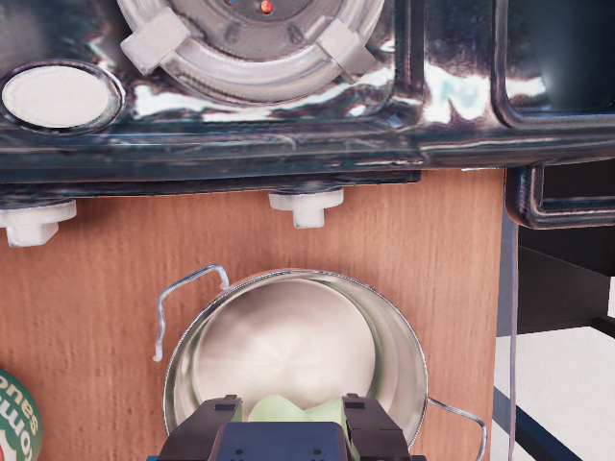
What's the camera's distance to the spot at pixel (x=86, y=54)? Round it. 15cm
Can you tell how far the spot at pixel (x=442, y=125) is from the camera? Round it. 17cm
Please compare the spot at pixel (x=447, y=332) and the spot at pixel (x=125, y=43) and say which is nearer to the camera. The spot at pixel (x=125, y=43)
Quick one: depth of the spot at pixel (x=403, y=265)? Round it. 22cm
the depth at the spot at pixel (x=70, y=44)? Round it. 14cm
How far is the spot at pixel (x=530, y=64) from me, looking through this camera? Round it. 20cm
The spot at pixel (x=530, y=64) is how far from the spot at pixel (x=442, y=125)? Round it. 7cm
